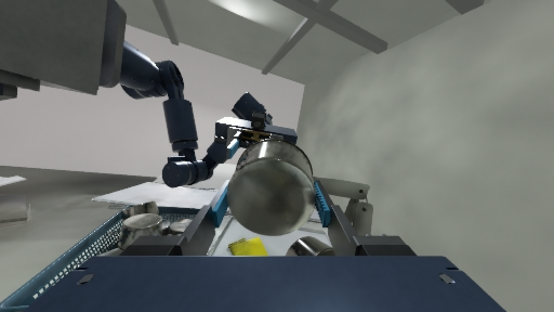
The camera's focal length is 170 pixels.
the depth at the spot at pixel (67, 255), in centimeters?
31.8cm

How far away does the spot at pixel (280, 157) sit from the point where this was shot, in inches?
5.5in

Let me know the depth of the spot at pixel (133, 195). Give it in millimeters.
712mm

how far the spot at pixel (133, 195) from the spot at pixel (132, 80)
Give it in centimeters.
50.9cm

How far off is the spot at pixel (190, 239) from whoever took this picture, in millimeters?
95mm

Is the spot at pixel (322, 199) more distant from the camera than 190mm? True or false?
False

